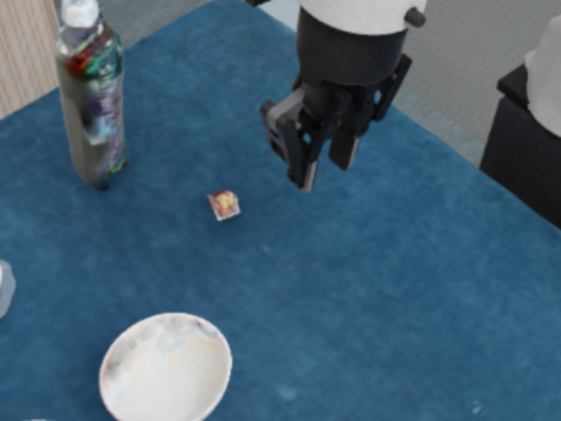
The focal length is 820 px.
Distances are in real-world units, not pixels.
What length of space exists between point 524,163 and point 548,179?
0.038 m

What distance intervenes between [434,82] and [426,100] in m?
0.066

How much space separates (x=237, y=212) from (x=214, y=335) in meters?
0.175

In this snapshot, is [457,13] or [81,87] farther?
[457,13]

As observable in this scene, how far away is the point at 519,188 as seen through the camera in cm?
105.9

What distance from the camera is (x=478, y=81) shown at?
2074mm

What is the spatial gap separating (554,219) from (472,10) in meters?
1.330

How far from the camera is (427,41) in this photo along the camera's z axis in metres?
2.161

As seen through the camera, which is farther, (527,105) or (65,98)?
(527,105)

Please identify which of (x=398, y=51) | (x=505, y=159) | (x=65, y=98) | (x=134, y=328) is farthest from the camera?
(x=505, y=159)

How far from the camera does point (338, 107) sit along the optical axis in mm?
585

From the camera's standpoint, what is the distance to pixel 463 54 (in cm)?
213.2

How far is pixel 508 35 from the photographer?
2.174m

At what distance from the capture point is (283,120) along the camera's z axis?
566 millimetres

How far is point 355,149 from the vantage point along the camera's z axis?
2.184 feet

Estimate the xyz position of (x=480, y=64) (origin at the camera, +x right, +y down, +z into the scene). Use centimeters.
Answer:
(51.7, -37.7, 211.0)

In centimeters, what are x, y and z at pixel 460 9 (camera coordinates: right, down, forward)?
(49.2, -54.9, 223.5)
